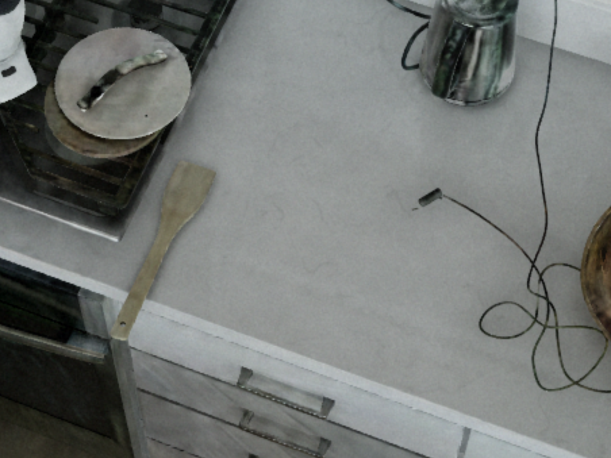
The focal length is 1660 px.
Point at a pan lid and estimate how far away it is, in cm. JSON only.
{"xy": [120, 68], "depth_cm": 243.0}
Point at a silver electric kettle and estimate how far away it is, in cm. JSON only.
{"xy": [485, 35], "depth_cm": 236.3}
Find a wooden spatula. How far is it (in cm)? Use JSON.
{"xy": [184, 177], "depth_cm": 244.1}
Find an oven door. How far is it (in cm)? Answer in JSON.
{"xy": [20, 343], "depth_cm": 271.7}
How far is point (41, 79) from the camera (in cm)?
256.0
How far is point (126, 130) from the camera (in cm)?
240.8
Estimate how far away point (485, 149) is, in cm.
246.3
